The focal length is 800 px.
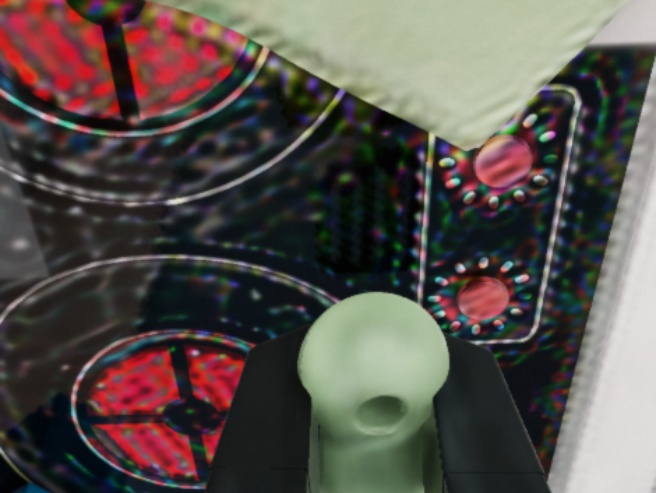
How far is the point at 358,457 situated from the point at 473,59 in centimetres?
7.2

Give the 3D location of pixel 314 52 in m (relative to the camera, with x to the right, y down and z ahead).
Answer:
(-0.002, -0.034, 0.139)

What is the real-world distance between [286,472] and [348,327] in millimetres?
20

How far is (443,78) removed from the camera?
14.3 cm

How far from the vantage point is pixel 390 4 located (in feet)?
0.440

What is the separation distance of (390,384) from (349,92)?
0.065 m

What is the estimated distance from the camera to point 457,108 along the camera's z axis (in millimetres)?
147

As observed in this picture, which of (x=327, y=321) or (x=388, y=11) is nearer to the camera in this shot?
(x=327, y=321)

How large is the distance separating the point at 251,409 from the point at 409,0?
0.241ft

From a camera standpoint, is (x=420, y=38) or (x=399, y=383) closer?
(x=399, y=383)

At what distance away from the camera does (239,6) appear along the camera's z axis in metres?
0.134

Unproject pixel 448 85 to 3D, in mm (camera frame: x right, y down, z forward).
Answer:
(22, -29, 144)

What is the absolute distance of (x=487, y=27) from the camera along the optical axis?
0.137 m

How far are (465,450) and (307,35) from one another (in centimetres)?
7.6

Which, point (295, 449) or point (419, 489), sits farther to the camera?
point (419, 489)

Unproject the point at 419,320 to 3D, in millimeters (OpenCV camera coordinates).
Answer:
(12, 10, 105)

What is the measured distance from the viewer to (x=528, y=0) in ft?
0.438

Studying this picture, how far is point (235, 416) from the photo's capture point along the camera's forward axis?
0.335ft

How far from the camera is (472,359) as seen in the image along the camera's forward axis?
0.111 m

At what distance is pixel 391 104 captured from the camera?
14.7cm
